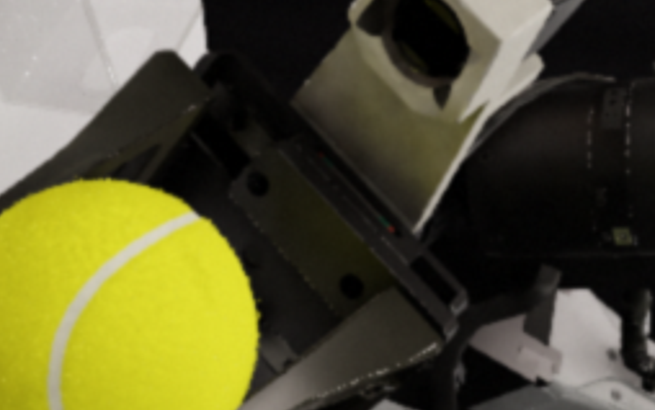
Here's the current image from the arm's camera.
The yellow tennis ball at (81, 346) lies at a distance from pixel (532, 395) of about twenty-six centimetres.
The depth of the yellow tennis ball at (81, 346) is fifteen centimetres.
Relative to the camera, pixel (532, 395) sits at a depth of thirty-seven centimetres.
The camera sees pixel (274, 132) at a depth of twenty-five centimetres.
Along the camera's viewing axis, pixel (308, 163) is twenty-three centimetres out.
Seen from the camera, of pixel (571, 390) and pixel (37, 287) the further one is pixel (571, 390).
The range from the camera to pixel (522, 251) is thirty centimetres.
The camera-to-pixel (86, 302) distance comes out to fifteen centimetres.
